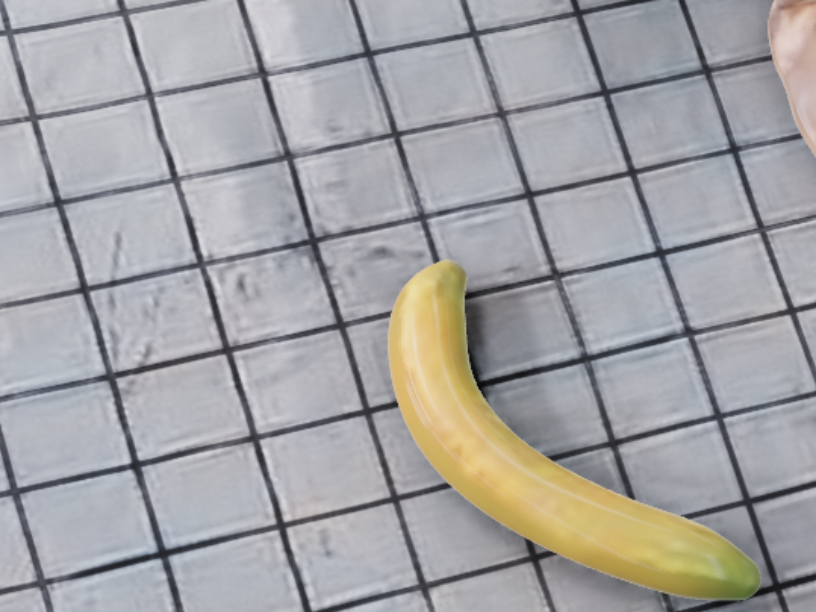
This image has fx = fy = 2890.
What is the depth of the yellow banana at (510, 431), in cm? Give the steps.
Actual size ≈ 15.9 cm
Endpoints: (392, 311), (673, 595)
Size in pixels = √((673 − 392)² + (595 − 311)²) = 400 px
Distance = focal length × actual size / size in pixels = 2890 × 15.9 / 400 = 114.9 cm
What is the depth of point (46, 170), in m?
1.158
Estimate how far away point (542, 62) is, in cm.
123.3
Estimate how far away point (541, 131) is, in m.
1.223
